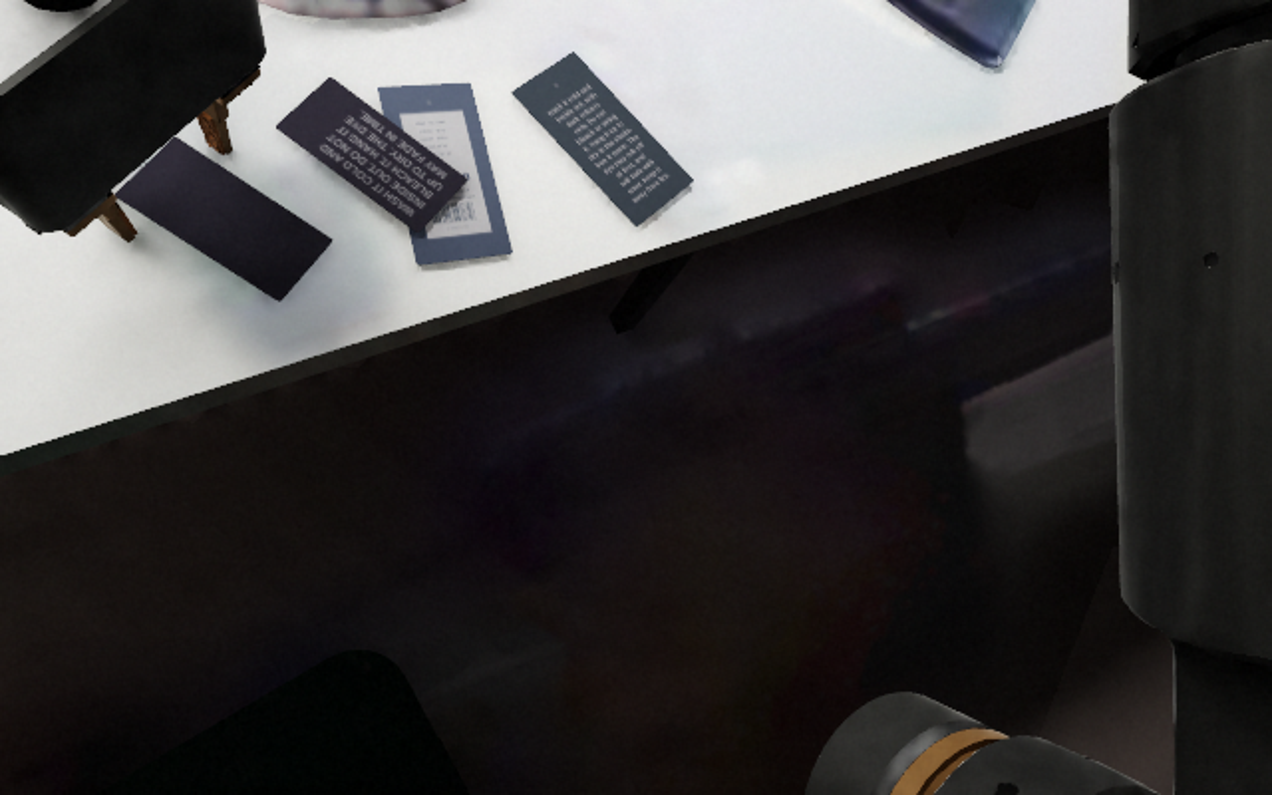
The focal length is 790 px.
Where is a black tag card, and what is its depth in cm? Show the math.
Location: (589, 118)
Edges: (541, 71), (665, 204)
Apparent size = sqrt((665 - 541)**2 + (204 - 71)**2) = 182 px
True size ~ 12.0 cm
Distance = focal length * true size / apparent size = 790 * 12.0 / 182 = 52.1 cm
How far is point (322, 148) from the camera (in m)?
0.463
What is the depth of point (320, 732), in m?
0.968
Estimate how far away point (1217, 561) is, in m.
0.156
